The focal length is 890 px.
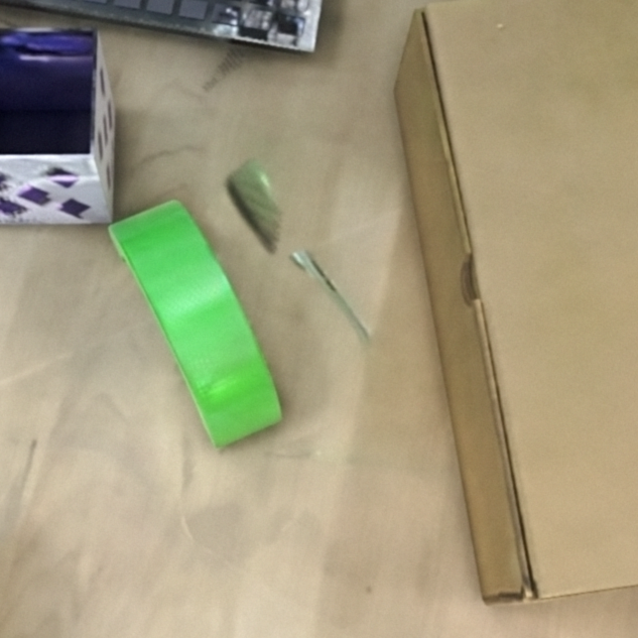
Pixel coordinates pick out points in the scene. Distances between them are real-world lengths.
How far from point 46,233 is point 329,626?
28.4cm

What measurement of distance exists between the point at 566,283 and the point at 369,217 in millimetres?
142

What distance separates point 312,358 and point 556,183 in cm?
16.4

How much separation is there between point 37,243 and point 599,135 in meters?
0.32

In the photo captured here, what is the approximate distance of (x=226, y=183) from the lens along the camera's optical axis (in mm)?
553

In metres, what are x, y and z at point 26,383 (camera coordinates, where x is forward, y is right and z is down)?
(0.503, -0.169, 0.037)

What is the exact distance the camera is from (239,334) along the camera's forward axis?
1.495 feet

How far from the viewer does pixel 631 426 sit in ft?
1.42

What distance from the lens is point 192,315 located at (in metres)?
0.45

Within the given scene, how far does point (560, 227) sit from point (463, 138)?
69 mm

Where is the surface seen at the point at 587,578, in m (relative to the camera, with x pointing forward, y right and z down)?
(0.408, 0.124, 0.120)

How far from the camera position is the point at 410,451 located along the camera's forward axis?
1.665 feet

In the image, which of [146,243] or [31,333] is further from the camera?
[31,333]

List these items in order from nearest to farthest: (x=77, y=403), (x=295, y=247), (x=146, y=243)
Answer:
(x=146, y=243), (x=77, y=403), (x=295, y=247)

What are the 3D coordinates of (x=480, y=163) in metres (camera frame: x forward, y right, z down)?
(0.476, 0.084, -0.080)

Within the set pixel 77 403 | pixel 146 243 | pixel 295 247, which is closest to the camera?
pixel 146 243

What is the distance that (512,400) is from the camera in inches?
17.11

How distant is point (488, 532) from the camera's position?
0.46m

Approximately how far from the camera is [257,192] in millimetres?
553

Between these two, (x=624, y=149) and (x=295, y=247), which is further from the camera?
(x=295, y=247)

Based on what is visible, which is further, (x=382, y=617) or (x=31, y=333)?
(x=31, y=333)

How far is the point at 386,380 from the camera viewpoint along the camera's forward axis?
0.52 m

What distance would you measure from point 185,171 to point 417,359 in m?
0.18
